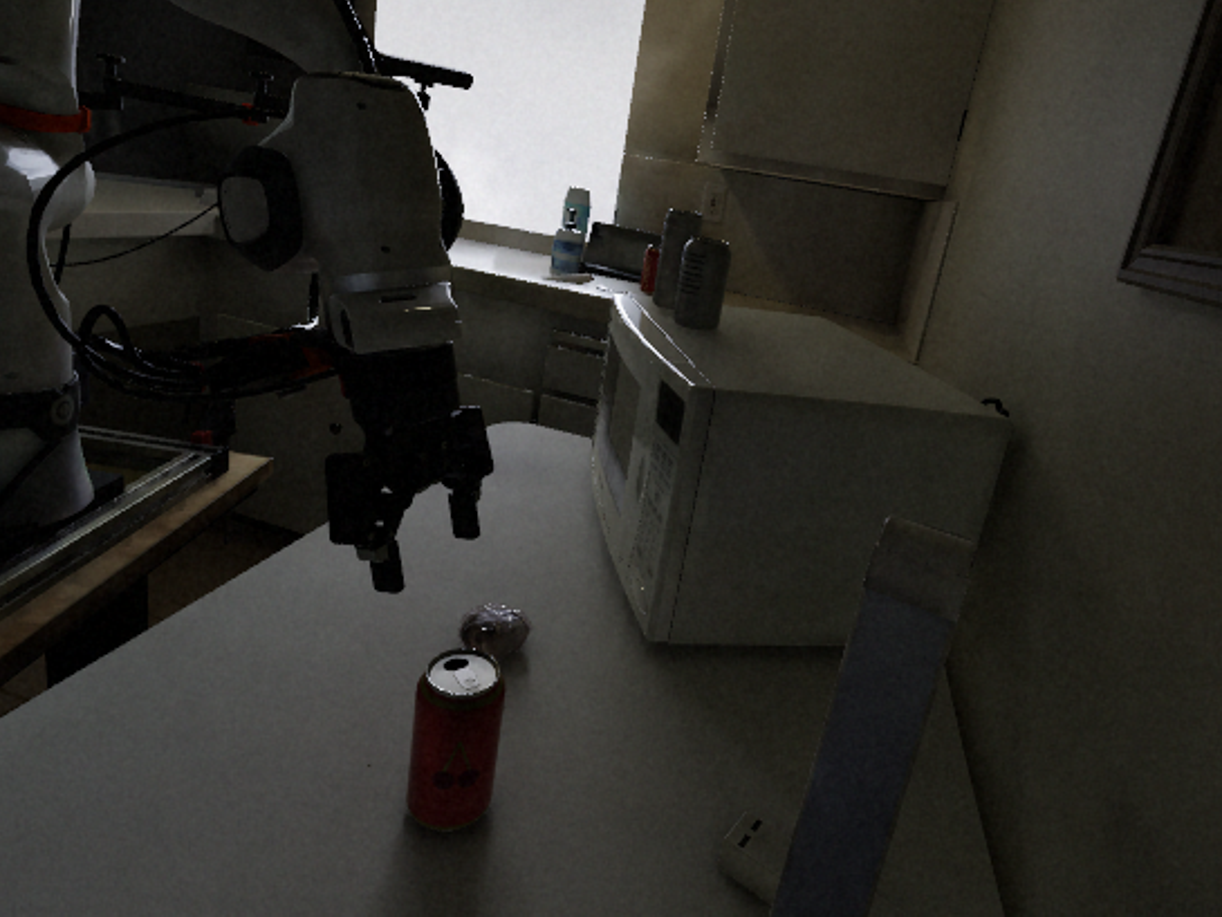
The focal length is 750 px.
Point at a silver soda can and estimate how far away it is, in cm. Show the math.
Location: (716, 261)
Endpoints: (694, 329), (710, 237)
Size in the image = √((710 - 694)² + (329 - 237)²) = 93 px
Actual size ≈ 12.4 cm
Depth = focal length · actual size / size in the image = 750 · 12.4 / 93 = 100.0 cm
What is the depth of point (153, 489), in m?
0.905
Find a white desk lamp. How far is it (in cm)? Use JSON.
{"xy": [828, 853], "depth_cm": 29.4}
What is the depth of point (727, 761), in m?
0.681
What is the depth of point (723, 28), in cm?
180.5
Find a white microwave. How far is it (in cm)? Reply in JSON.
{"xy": [741, 489], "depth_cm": 77.4}
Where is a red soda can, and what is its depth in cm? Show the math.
Location: (469, 700)
Endpoints: (413, 735), (499, 742)
Size in the image = √((499 - 413)² + (742 - 735)²) = 86 px
Actual size ≈ 6.4 cm
Depth = focal length · actual size / size in the image = 750 · 6.4 / 86 = 55.8 cm
